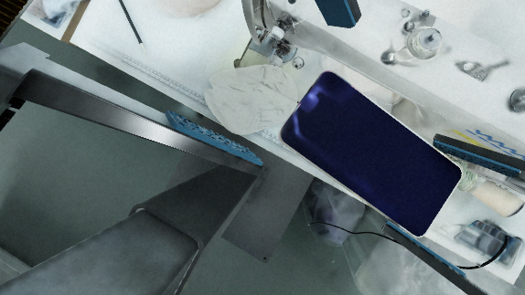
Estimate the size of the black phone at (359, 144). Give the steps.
Actual size ≈ 15.8 cm
Edge pixels: (299, 101), (444, 205)
Size in pixels = √((444 − 299)² + (205 − 101)²) = 178 px
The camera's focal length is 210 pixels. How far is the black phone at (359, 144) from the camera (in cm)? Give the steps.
Distance = focal length × actual size / size in pixels = 210 × 15.8 / 178 = 18.6 cm
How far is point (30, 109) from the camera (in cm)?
131.2
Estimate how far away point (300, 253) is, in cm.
118.9
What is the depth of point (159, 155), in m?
1.253
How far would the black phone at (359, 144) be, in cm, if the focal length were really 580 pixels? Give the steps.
Distance = focal length × actual size / size in pixels = 580 × 15.8 / 178 = 51.5 cm
